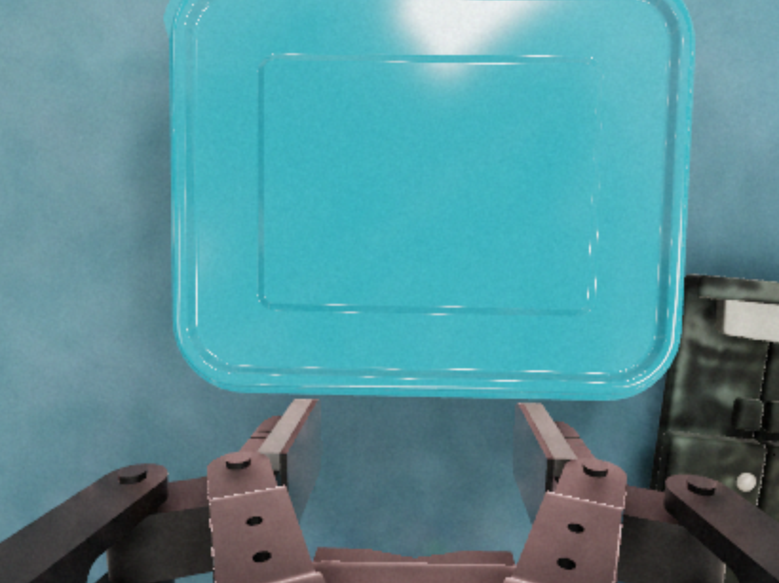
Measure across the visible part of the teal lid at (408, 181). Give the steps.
True span ≈ 13.7 cm
Edge pixels: (171, 177), (687, 186)
Apparent span = √((687 - 171)² + (186 - 177)²) = 516 px
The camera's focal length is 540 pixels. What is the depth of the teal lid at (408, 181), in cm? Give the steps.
Distance from the camera = focal length × true span / apparent span = 540 × 13.7 / 516 = 14.3 cm
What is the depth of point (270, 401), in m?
0.186
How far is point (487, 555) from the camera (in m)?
0.084
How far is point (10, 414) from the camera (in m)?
0.189
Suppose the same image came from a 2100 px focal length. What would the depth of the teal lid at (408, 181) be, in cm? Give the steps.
Distance from the camera = focal length × true span / apparent span = 2100 × 13.7 / 516 = 55.8 cm
